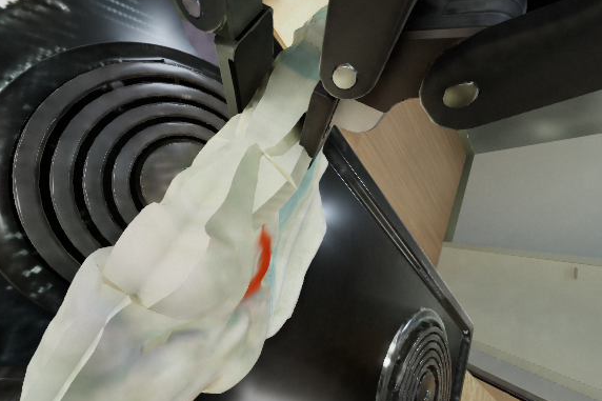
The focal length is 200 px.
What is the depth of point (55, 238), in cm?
9.9
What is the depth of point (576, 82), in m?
0.026
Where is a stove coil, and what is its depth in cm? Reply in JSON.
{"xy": [167, 153], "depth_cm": 12.6}
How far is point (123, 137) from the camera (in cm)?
14.2
